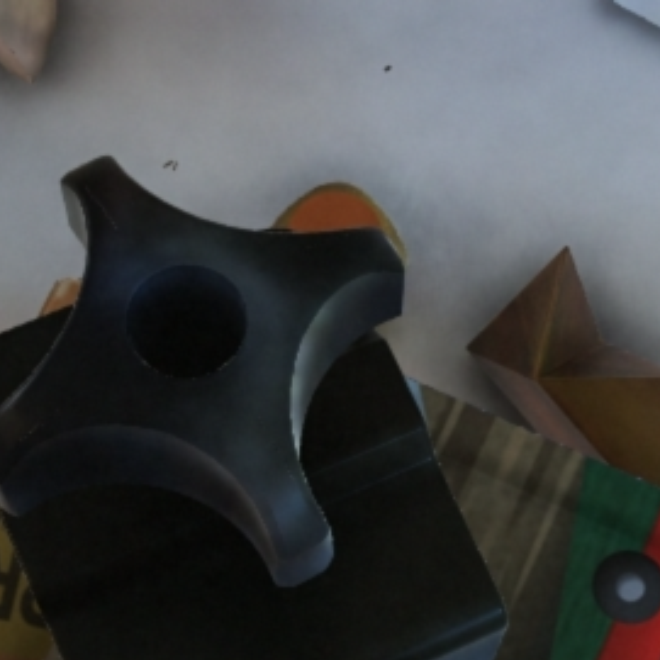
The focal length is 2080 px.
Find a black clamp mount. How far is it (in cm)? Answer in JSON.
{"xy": [210, 466], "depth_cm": 18.9}
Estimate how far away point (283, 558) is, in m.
0.191
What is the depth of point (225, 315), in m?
0.199
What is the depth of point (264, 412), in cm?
18.6
